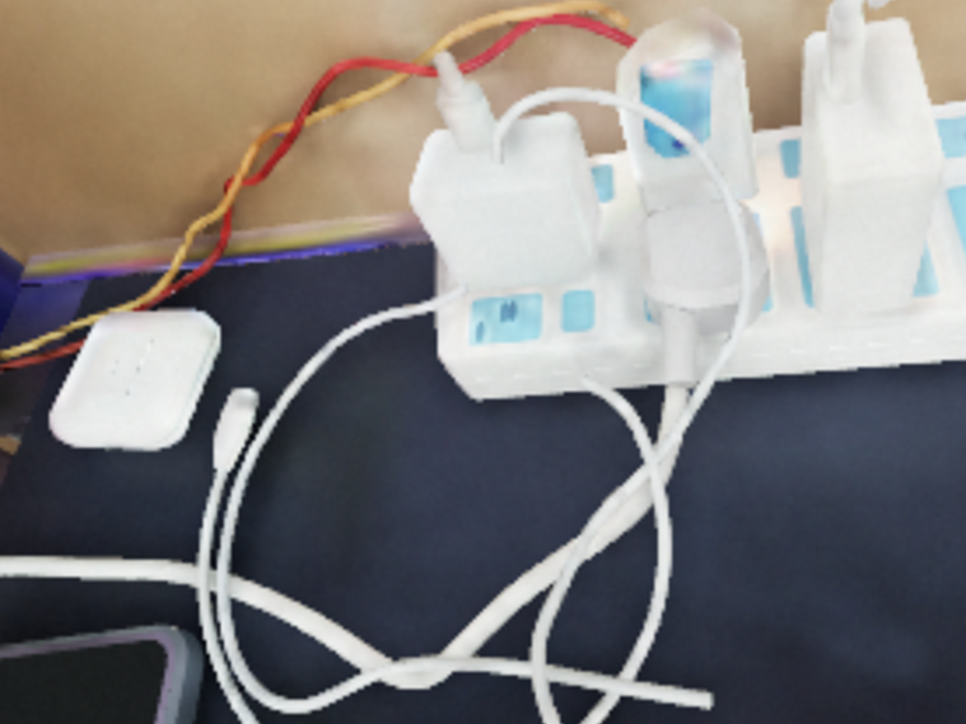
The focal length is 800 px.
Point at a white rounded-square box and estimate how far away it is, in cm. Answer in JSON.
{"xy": [117, 382], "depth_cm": 25.5}
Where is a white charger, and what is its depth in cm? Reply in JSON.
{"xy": [855, 257], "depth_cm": 18.1}
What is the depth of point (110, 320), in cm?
27.1
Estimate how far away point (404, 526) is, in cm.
23.0
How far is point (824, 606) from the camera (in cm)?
19.6
